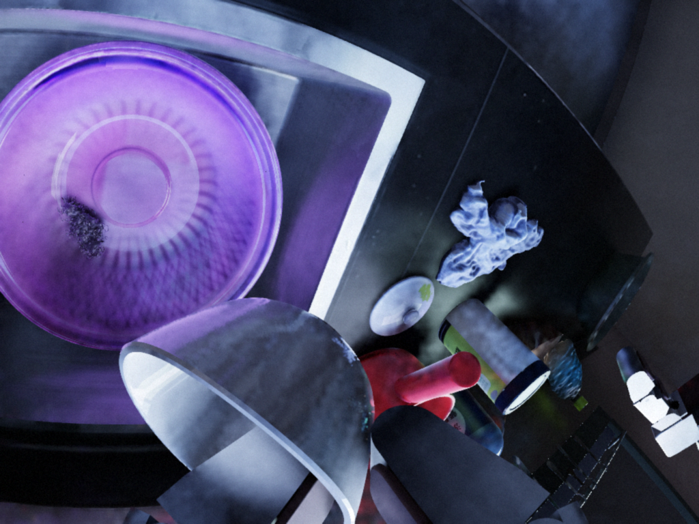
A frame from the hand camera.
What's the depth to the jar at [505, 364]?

38.1 cm.

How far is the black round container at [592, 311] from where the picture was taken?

74.7 cm.

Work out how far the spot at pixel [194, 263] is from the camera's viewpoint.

41.3 cm.

